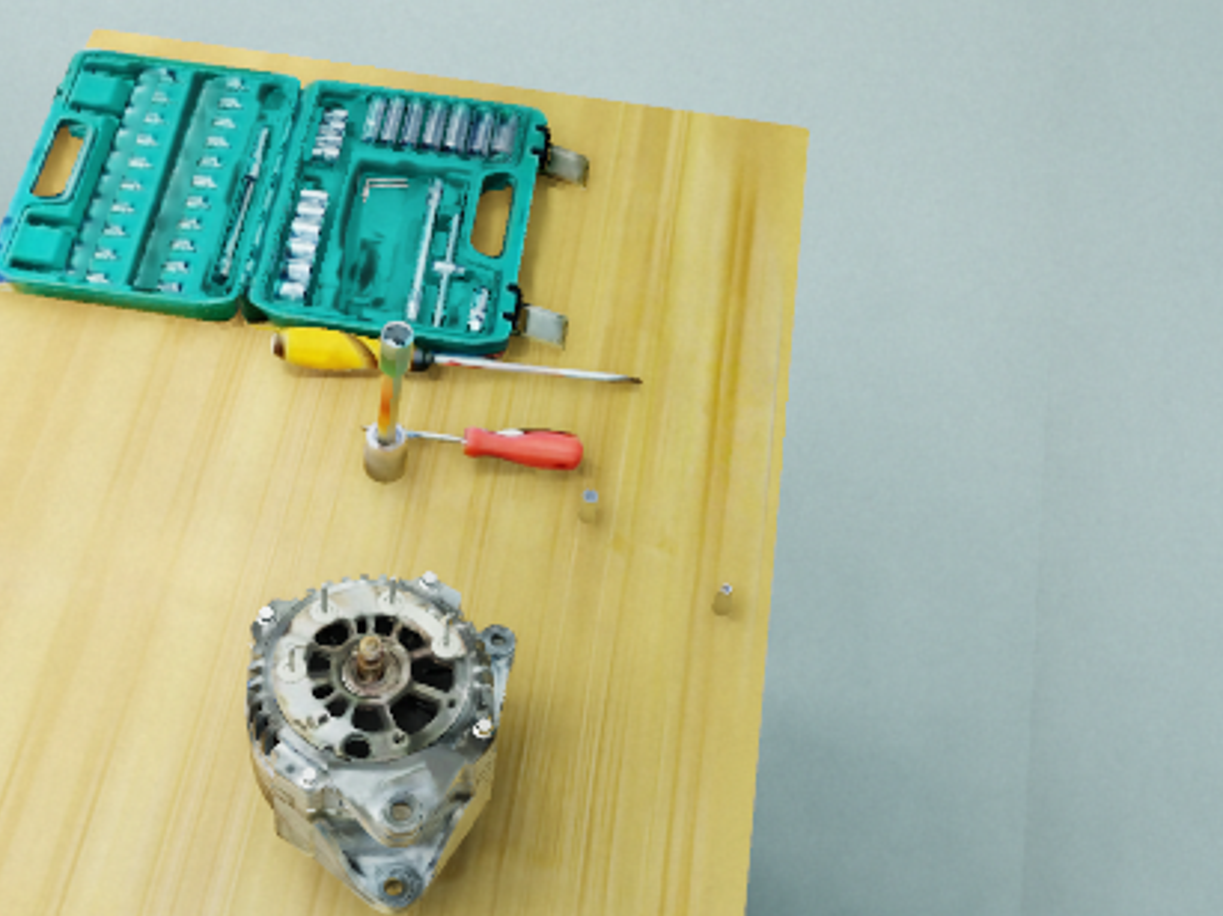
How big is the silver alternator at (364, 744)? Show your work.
True size ≈ 17.1 cm
Edge pixels: (341, 879), (393, 577)
Apparent size = √((393 − 341)² + (879 − 577)²) = 306 px
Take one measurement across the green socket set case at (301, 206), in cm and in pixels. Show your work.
True size ≈ 39.1 cm
Edge pixels: (24, 169), (523, 236)
Apparent size = √((523 − 24)² + (236 − 169)²) = 503 px
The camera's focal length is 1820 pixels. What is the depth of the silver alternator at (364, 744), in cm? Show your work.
Depth = focal length × true size ÷ apparent size = 1820 × 17.1 ÷ 306 = 101.7 cm
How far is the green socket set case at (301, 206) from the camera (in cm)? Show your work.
Depth = focal length × true size ÷ apparent size = 1820 × 39.1 ÷ 503 = 141.5 cm
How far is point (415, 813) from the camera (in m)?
0.95
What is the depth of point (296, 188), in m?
1.41
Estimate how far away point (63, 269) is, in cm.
135.5
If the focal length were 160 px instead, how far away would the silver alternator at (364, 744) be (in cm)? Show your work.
Depth = focal length × true size ÷ apparent size = 160 × 17.1 ÷ 306 = 8.9 cm
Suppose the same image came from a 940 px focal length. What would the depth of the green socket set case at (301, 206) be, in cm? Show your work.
Depth = focal length × true size ÷ apparent size = 940 × 39.1 ÷ 503 = 73.1 cm
